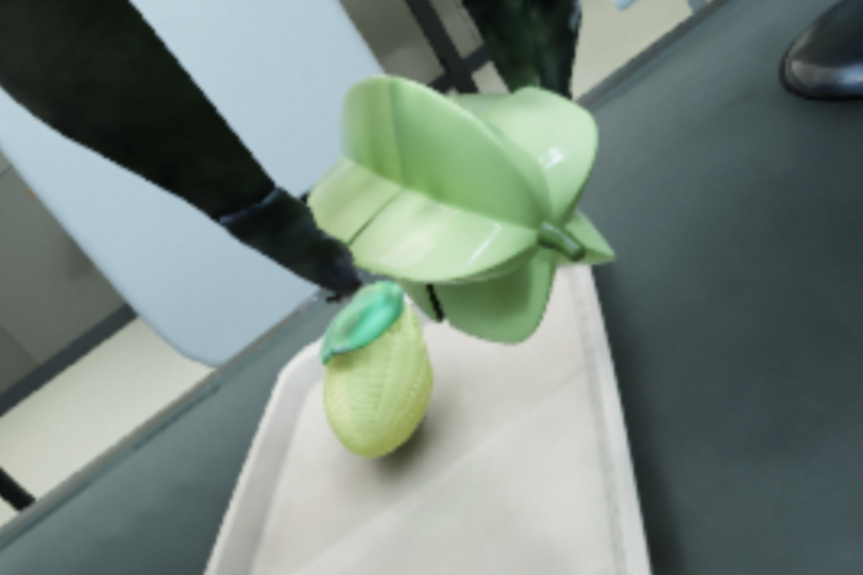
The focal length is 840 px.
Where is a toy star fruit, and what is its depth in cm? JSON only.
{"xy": [489, 263], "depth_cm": 13.4}
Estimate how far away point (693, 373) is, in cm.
24.9
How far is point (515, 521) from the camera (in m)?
0.237
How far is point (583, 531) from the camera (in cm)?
22.1
